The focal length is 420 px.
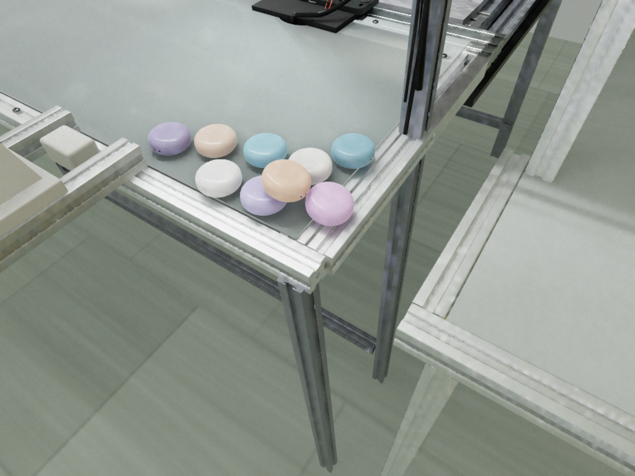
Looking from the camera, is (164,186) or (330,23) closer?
(164,186)

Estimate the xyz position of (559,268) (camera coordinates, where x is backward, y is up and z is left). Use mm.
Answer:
(-376, -27, -217)

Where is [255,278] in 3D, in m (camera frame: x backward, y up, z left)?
(-1.111, -0.108, 0.164)

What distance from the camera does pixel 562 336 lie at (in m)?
0.33

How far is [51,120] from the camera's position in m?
0.50

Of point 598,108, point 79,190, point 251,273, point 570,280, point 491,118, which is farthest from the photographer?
point 491,118

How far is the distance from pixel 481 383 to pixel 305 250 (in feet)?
0.62

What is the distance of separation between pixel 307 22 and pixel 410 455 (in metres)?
0.68

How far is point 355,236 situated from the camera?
0.44 metres

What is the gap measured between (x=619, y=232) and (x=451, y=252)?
0.17 meters

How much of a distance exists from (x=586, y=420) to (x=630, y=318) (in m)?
0.10

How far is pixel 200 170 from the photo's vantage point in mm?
444

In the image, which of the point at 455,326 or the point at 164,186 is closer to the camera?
the point at 455,326

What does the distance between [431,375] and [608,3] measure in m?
0.33

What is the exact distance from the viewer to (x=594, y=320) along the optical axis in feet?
1.12

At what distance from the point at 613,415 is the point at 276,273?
0.29m

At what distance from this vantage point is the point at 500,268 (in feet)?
1.24

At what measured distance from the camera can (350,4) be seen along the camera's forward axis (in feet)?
2.35

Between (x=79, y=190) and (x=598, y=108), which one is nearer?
(x=79, y=190)

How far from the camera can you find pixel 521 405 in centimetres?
31.6

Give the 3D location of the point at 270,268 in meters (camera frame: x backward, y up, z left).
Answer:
(-0.414, -0.030, 0.046)

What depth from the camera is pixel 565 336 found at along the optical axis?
33.3 cm

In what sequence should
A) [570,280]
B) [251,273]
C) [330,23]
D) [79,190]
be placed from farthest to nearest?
[251,273] > [330,23] > [79,190] > [570,280]
